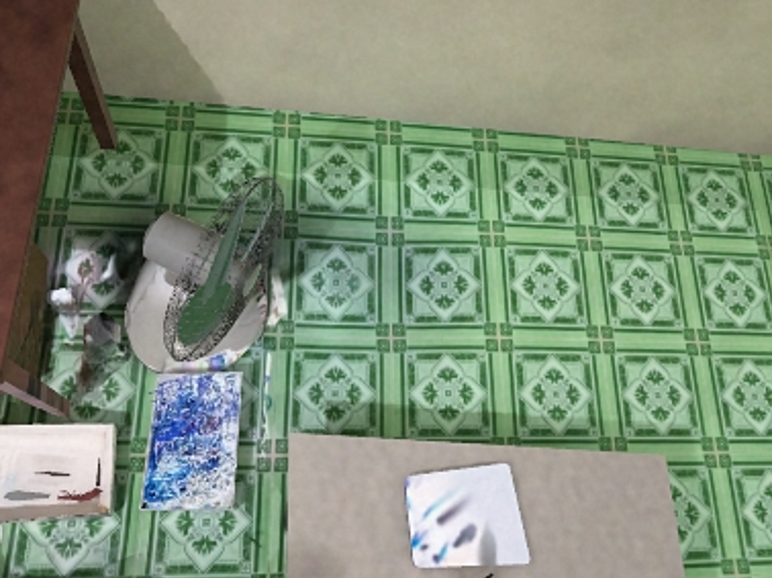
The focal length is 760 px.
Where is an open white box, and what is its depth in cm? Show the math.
Position in the image: (1, 462)
Endpoints: (33, 425), (35, 520)
Apparent size = sqrt((35 - 33)^2 + (520 - 425)^2) = 95 px
Physical size ≈ 20.6 cm
Distance from the camera = focal length * physical size / apparent size = 760 * 20.6 / 95 = 164.8 cm
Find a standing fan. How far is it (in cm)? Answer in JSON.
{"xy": [211, 286], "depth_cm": 148.5}
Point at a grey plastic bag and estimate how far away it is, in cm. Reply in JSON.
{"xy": [105, 342], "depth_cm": 182.1}
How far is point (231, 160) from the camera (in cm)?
211.9
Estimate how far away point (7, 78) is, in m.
1.33
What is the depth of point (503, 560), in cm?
163.7
